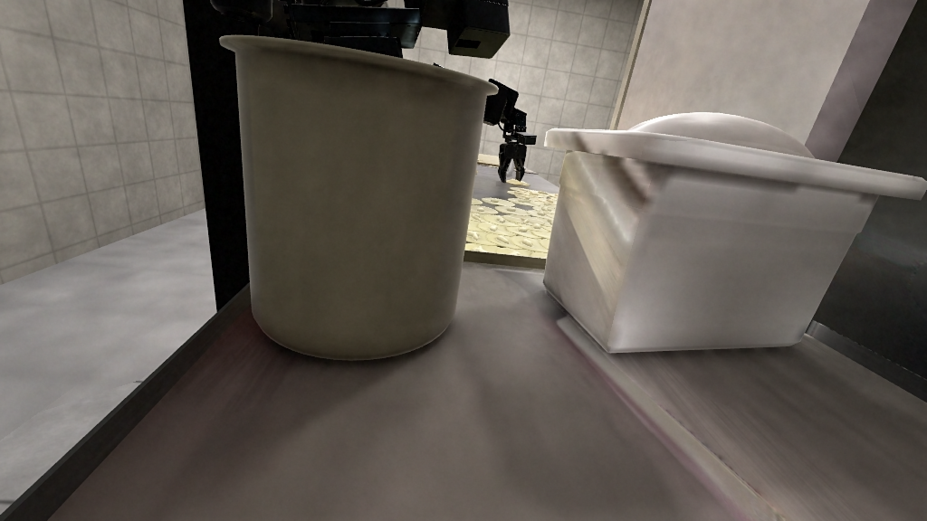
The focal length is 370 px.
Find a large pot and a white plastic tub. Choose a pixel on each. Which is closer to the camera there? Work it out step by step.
Large pot: pixel (377, 277), depth ≈ 24.9 cm
White plastic tub: pixel (654, 221), depth ≈ 29.0 cm
Depths: 24.9 < 29.0
Answer: large pot
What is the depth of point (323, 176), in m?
0.222
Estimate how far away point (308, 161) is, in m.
0.220
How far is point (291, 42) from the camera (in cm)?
19.2
